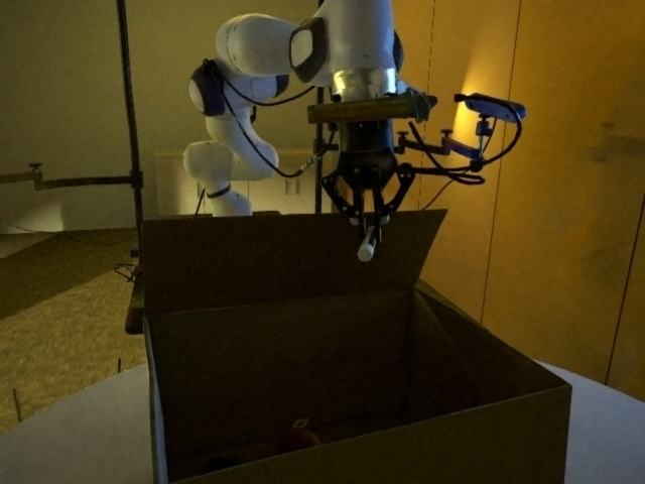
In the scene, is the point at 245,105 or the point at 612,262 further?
the point at 612,262

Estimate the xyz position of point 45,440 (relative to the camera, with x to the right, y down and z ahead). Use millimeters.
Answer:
(-477, 341, 868)

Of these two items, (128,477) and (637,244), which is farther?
(637,244)

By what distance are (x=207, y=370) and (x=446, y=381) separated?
386 millimetres

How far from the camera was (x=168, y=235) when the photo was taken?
65.8cm

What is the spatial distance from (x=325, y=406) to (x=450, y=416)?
0.411 metres

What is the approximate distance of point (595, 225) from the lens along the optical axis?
2.116 meters

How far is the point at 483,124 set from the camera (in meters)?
1.107

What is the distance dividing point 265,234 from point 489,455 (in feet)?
1.287

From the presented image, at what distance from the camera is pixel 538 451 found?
0.587 meters

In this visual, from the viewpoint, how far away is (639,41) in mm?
1865

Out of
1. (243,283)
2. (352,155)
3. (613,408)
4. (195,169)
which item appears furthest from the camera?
(195,169)

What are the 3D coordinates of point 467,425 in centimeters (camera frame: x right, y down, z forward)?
(15.3, 19.4, 53.4)

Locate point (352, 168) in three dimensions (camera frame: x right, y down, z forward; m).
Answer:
(0.041, -0.100, 0.686)

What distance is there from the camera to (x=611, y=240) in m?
2.042

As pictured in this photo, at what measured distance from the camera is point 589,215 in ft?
7.032

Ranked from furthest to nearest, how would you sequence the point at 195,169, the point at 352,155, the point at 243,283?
the point at 195,169
the point at 243,283
the point at 352,155

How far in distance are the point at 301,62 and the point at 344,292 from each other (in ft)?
1.213

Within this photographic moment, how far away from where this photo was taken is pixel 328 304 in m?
0.841

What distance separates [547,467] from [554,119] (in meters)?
2.051

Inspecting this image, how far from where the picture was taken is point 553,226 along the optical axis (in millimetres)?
2348

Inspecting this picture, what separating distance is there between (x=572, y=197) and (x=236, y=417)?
1930 millimetres
